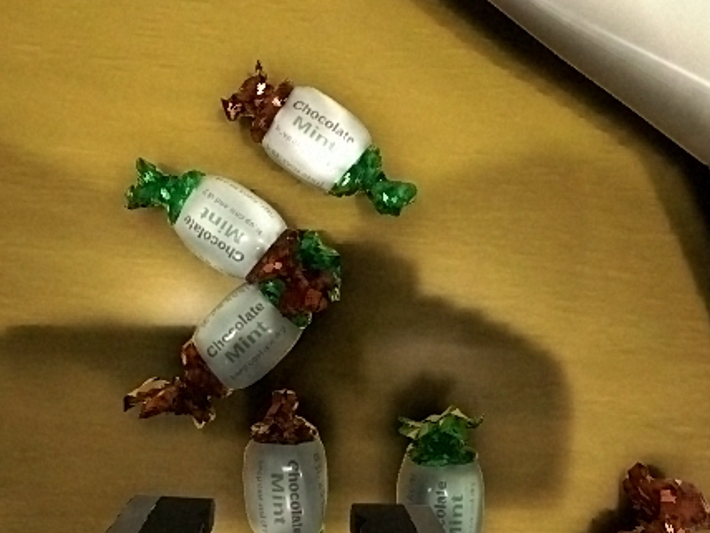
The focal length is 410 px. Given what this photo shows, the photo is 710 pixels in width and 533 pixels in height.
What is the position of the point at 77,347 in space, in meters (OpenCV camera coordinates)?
(-0.070, 0.020, 0.094)

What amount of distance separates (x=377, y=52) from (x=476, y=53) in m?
0.03

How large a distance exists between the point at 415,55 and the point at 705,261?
0.311ft

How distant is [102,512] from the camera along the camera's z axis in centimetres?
9.5

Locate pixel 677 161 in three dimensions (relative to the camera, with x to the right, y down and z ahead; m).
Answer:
(0.084, -0.028, 0.121)

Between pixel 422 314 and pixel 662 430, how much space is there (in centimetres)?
7.1

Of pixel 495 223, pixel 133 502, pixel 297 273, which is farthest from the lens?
pixel 495 223

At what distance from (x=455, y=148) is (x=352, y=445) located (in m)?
0.08

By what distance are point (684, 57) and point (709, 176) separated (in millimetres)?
42

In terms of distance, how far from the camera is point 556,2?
0.305ft

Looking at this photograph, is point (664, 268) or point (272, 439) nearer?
point (272, 439)

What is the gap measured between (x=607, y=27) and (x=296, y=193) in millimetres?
76

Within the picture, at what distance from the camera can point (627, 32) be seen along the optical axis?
0.309ft

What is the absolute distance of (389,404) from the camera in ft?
0.35

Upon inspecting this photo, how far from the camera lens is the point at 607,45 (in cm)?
9.5

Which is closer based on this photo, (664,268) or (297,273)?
(297,273)

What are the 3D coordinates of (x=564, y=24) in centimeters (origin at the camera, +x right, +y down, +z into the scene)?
(4.4, -5.2, 9.4)

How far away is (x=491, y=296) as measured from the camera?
112mm

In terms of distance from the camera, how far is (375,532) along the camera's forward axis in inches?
2.69

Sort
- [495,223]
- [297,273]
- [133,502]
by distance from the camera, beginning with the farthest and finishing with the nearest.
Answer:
[495,223] > [297,273] > [133,502]

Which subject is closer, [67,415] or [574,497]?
[67,415]

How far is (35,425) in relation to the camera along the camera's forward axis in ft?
0.30

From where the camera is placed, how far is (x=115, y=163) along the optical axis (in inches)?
3.82
